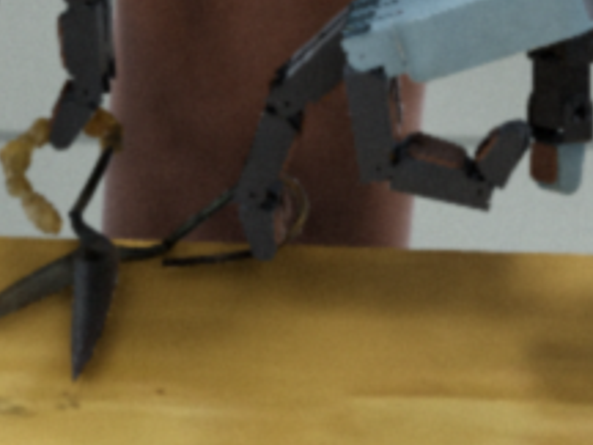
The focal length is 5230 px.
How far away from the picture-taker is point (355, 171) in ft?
8.330

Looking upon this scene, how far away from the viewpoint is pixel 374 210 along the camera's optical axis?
2.564 m

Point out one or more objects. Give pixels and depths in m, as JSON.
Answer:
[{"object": "dark scissors", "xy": [78, 273], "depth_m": 2.400}]

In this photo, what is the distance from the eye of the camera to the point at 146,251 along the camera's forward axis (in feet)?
7.946

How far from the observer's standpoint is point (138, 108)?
2.541 metres

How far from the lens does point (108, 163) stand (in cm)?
247.9

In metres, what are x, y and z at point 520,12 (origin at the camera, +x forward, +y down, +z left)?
(2.291, -0.092, -0.098)

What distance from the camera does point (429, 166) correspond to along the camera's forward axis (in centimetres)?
232.1

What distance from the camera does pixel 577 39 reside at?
2.408 m

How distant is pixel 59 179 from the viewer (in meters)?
3.751

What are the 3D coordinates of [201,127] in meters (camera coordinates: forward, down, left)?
(2.517, -0.046, 0.046)
